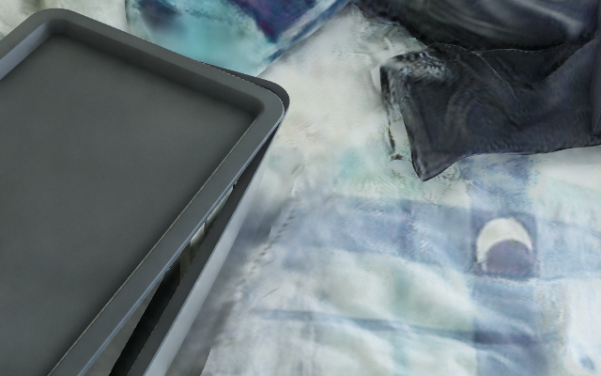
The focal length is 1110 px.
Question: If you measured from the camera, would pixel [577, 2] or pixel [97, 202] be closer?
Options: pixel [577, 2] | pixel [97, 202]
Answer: pixel [97, 202]

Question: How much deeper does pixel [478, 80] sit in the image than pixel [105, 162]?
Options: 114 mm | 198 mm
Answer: 198 mm

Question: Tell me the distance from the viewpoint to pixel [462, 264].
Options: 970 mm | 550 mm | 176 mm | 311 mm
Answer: 970 mm

